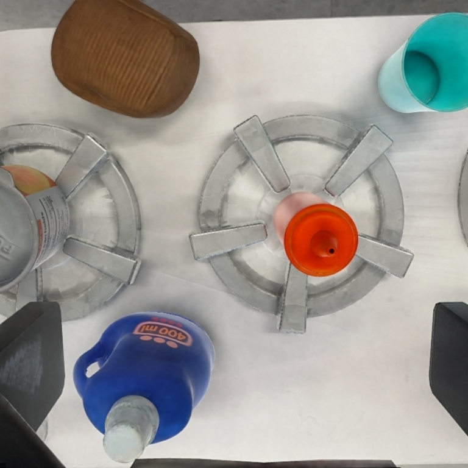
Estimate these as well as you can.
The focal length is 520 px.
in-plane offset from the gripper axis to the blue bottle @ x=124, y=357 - 0.060 m left; 0.065 m down
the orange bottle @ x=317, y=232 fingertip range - 0.110 m
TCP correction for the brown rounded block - 0.056 m left; 0.085 m up
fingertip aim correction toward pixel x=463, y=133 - 0.144 m right; 0.051 m up
